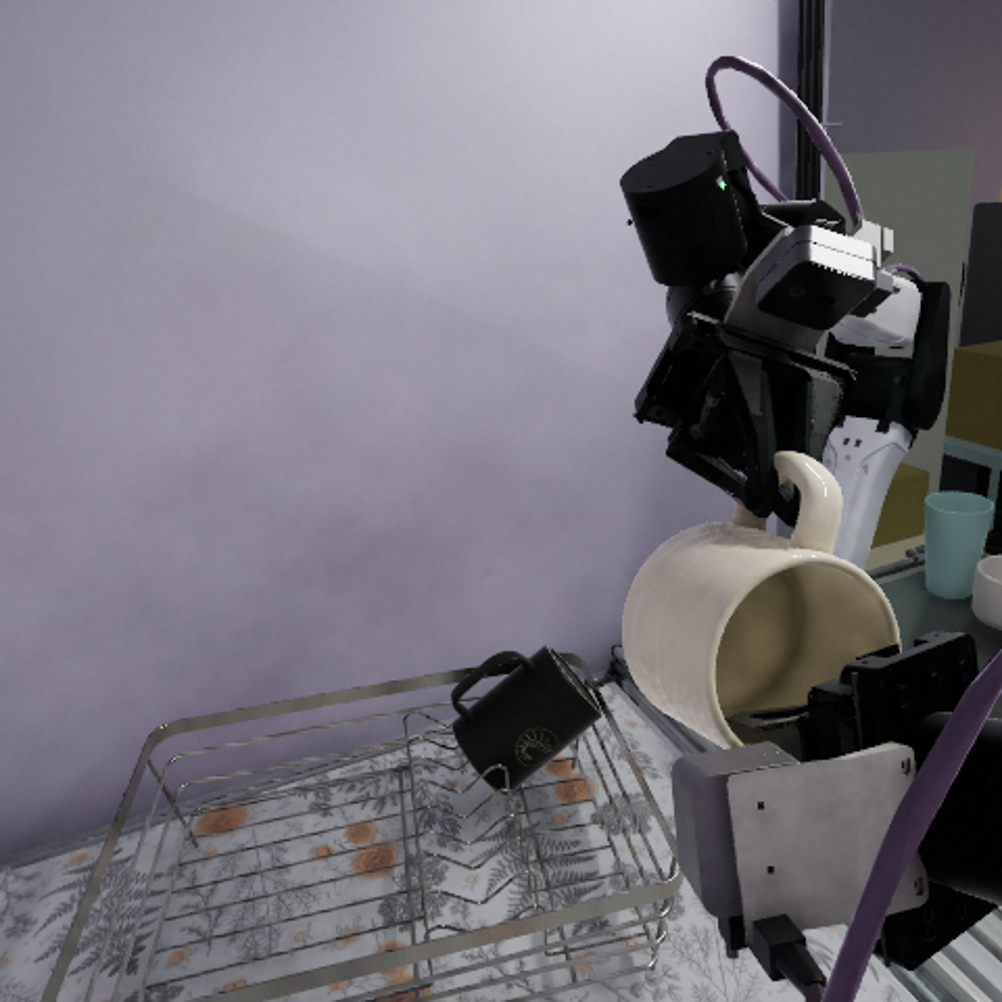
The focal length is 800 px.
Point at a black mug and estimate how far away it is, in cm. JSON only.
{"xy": [495, 729], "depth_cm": 69.6}
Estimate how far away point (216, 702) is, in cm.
83.4
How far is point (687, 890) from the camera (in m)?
0.66
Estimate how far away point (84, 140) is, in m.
0.66
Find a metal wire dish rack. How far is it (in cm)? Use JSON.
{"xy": [541, 919], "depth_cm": 50.8}
